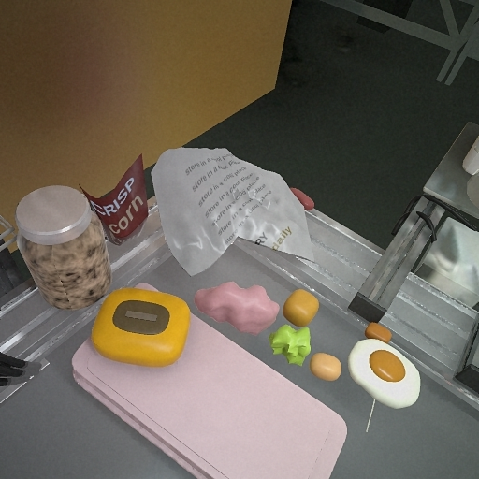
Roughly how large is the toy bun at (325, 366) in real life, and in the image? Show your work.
True size ≈ 2.5 cm
Edge pixels: (309, 361), (340, 371)
Size in the image = √((340 - 309)² + (371 - 361)²) = 33 px
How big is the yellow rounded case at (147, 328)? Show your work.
True size ≈ 6.7 cm
Edge pixels: (95, 319), (187, 335)
Size in the image = √((187 - 95)² + (335 - 319)²) = 93 px
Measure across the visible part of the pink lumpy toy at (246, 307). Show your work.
True size ≈ 6.3 cm
Edge pixels: (206, 289), (275, 320)
Size in the image = √((275 - 206)² + (320 - 289)²) = 76 px
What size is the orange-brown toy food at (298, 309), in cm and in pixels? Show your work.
True size ≈ 3.1 cm
Edge pixels: (290, 322), (310, 293)
Size in the image = √((310 - 290)² + (322 - 293)²) = 35 px
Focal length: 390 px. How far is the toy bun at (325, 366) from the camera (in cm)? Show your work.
Distance = focal length × true size / size in the image = 390 × 2.5 / 33 = 29.5 cm
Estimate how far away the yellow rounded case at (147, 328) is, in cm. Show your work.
Distance = focal length × true size / size in the image = 390 × 6.7 / 93 = 28.1 cm
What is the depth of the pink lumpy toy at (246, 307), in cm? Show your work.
Distance = focal length × true size / size in the image = 390 × 6.3 / 76 = 32.3 cm
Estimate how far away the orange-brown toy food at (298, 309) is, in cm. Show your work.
Distance = focal length × true size / size in the image = 390 × 3.1 / 35 = 34.5 cm
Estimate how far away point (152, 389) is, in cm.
27.9
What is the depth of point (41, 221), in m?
0.276
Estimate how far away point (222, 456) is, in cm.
25.7
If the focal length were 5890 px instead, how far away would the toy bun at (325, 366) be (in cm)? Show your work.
Distance = focal length × true size / size in the image = 5890 × 2.5 / 33 = 446.2 cm
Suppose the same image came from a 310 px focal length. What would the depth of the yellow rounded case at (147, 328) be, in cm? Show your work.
Distance = focal length × true size / size in the image = 310 × 6.7 / 93 = 22.3 cm
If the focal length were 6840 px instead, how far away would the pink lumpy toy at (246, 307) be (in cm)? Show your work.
Distance = focal length × true size / size in the image = 6840 × 6.3 / 76 = 567.0 cm
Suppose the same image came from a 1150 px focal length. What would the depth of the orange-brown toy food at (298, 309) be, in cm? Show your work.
Distance = focal length × true size / size in the image = 1150 × 3.1 / 35 = 101.9 cm
